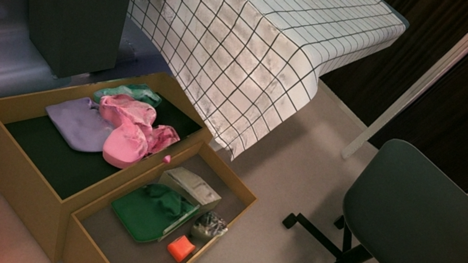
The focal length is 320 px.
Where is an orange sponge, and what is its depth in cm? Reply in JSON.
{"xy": [183, 249], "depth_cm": 71.2}
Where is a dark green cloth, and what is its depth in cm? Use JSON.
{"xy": [150, 217], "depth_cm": 70.9}
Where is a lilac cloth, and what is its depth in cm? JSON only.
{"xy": [79, 113], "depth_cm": 77.7}
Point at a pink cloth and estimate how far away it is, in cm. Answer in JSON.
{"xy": [117, 152], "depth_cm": 71.3}
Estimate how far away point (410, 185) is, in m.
0.90
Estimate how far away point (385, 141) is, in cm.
148.1
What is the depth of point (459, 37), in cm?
117.2
